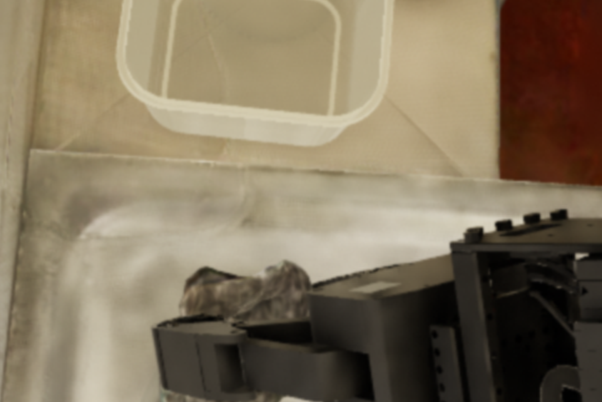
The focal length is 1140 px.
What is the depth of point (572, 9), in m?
1.602
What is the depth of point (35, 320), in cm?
62.1
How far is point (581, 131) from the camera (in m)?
1.556
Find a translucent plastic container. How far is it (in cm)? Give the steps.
Position in the image: (295, 44)
Endpoints: (122, 7), (390, 27)
Size in the image = sqrt((390 - 122)^2 + (27 - 7)^2) = 269 px
Actual size ≈ 14.7 cm
Distance = focal length * actual size / size in the image = 1140 * 14.7 / 269 = 62.3 cm
